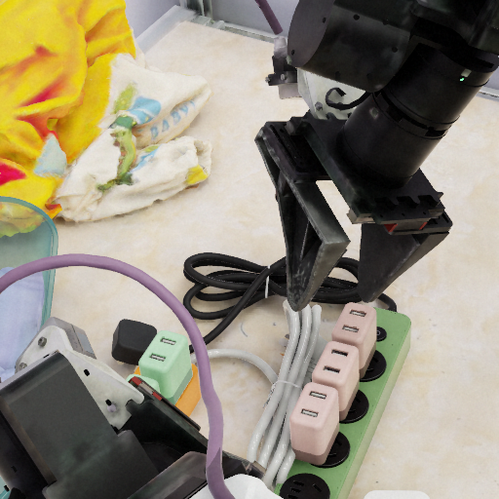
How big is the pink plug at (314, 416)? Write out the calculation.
Physical size ≈ 6.0 cm
Endpoints: (314, 383), (314, 464)
Size in pixels = 464 - 383 = 81 px
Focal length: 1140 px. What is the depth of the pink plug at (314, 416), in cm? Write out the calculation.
Depth = focal length * physical size / size in pixels = 1140 * 6.0 / 81 = 84.4 cm
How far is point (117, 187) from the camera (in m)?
1.115
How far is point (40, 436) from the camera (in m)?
0.524
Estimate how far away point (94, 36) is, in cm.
118.4
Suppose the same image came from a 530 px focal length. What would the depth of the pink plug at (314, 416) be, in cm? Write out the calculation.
Depth = focal length * physical size / size in pixels = 530 * 6.0 / 81 = 39.3 cm
